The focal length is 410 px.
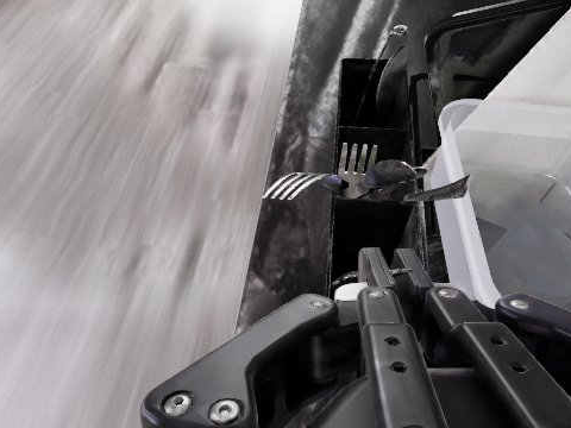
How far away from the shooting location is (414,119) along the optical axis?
1.141ft

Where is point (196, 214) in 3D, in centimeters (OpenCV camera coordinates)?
(-32.5, 0.2, 153.8)

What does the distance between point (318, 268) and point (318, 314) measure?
1.080 feet

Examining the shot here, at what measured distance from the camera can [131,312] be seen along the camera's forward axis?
1329mm

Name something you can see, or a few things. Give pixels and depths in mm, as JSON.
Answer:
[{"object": "metal cutlery", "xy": [464, 183], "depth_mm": 200}, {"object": "metal utensil", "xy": [393, 174], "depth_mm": 199}, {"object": "metal fork", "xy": [332, 186], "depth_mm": 280}]

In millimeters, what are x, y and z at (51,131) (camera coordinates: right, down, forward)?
(-1001, -355, 1811)

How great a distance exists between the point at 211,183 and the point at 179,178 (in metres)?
0.13

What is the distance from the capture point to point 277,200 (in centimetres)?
49.1

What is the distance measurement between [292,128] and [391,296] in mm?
461

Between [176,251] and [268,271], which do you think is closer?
[268,271]

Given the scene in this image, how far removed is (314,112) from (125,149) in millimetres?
1364

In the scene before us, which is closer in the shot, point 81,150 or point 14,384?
point 14,384

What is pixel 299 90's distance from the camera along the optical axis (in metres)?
0.60

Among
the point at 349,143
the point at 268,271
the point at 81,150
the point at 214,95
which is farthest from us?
the point at 214,95

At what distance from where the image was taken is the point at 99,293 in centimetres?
137.1

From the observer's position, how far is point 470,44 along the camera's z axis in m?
0.35

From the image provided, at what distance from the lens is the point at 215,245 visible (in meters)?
1.46

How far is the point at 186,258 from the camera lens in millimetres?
1434
